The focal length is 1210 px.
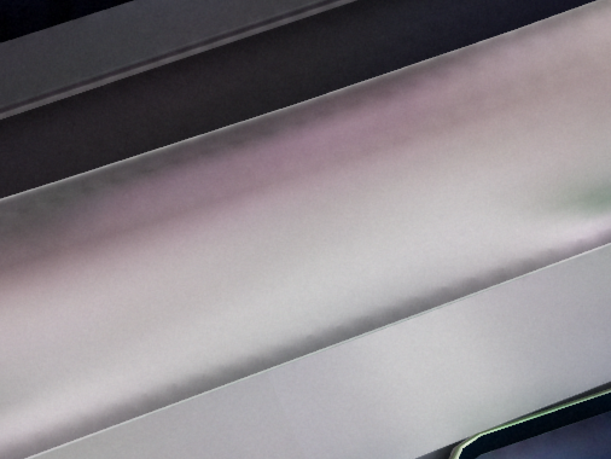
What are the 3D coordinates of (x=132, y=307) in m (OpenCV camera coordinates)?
(-0.028, 0.013, 0.193)

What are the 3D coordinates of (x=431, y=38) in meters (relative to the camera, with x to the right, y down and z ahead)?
(0.033, -0.051, 0.321)

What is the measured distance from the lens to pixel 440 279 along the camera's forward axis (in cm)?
21.9

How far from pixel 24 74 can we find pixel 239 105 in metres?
0.068

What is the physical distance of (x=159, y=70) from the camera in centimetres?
28.5

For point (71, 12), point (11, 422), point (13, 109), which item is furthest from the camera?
point (71, 12)

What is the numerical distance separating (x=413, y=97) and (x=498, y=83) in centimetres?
1.5

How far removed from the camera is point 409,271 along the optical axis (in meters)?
0.214

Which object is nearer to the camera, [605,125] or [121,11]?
[605,125]

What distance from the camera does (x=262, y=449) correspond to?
7.79 inches

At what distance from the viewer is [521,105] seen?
0.201 meters

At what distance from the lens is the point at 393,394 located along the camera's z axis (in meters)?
0.204

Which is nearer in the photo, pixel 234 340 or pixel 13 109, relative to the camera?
pixel 234 340

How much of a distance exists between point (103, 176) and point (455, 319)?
0.068 meters

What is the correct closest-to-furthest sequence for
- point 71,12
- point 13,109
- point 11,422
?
1. point 11,422
2. point 13,109
3. point 71,12

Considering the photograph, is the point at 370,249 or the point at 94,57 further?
the point at 94,57

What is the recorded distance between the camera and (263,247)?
0.196m

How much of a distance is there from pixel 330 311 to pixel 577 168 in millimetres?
50

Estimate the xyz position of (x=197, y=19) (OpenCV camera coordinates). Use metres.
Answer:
(-0.024, -0.046, 0.265)

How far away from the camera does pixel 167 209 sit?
0.186 meters

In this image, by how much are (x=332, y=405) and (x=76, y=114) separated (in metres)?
0.116

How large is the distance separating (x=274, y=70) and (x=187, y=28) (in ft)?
0.145

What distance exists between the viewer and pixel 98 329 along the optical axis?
0.194 meters
